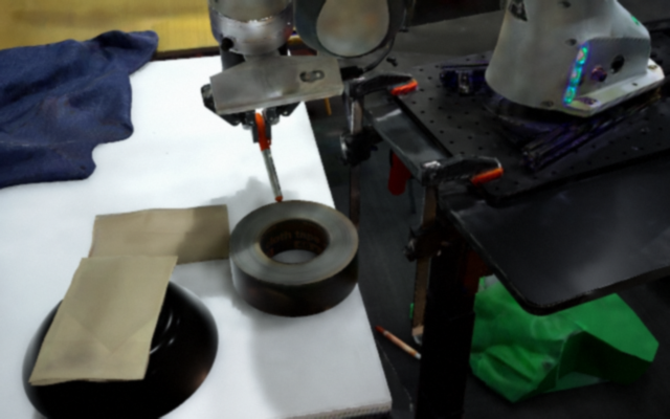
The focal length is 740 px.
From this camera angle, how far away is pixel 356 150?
3.369 ft

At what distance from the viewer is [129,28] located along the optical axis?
136.1 centimetres

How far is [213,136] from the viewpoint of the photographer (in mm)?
1090

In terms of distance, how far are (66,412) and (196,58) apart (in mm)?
739

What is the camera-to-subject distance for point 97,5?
1439 mm

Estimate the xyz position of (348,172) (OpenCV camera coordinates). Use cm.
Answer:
(4.0, -11.2, 224.1)

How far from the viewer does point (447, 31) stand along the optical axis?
3.843 ft

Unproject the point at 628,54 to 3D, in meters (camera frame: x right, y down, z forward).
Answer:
(0.354, -0.186, 0.893)

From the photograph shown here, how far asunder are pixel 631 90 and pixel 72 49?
86.3 centimetres

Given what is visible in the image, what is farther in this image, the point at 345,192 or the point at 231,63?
the point at 345,192

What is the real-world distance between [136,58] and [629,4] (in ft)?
2.665

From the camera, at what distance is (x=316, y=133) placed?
2408 millimetres

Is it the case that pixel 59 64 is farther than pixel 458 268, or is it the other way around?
pixel 59 64

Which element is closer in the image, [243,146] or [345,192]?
[243,146]

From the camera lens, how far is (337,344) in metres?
0.780

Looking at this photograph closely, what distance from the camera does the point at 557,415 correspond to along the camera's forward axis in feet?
5.125

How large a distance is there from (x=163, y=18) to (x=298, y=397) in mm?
908

